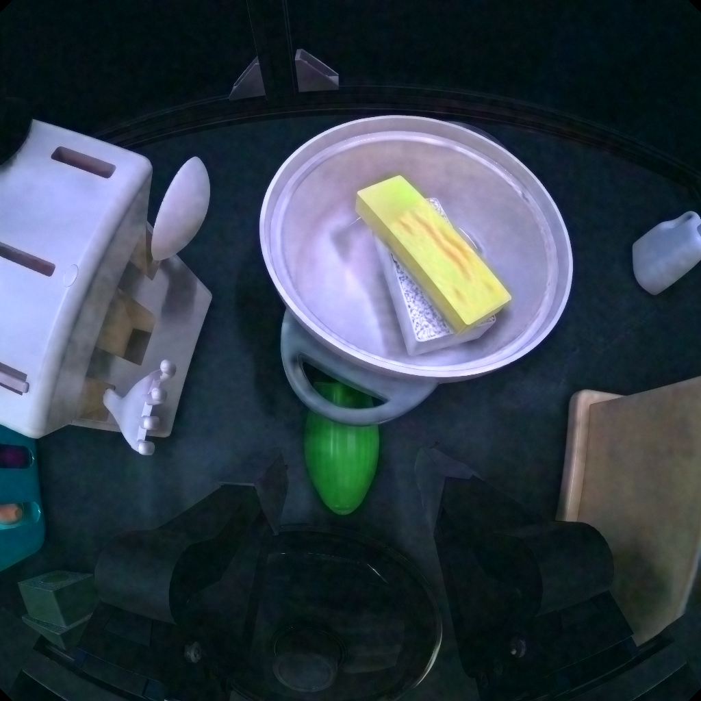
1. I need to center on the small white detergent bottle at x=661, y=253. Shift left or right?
right
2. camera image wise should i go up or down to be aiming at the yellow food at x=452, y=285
up
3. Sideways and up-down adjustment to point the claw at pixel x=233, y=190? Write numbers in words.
left: seven centimetres and up: eleven centimetres
